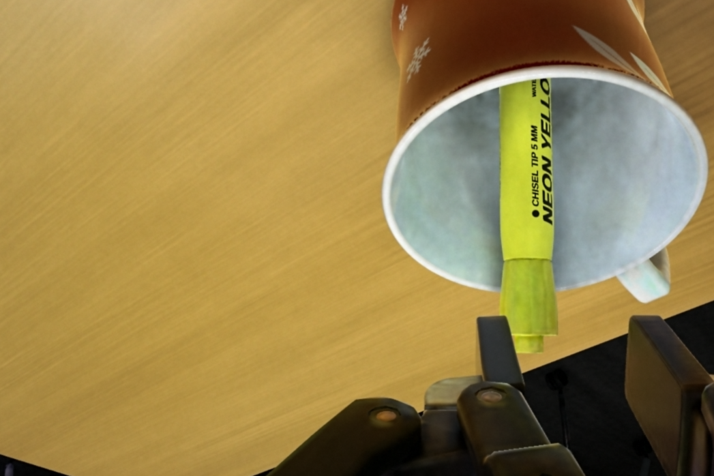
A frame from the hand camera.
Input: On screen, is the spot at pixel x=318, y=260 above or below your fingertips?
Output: above
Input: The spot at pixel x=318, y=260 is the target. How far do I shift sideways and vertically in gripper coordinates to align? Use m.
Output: left 0.093 metres, down 0.040 metres
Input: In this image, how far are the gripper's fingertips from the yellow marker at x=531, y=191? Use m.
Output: 0.065 metres
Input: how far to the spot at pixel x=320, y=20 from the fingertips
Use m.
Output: 0.158 metres
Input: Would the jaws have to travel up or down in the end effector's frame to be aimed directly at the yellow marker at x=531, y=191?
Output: up
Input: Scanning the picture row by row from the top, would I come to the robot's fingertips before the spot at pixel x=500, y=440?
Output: yes
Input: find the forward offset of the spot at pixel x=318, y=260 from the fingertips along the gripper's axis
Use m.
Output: 0.196 metres
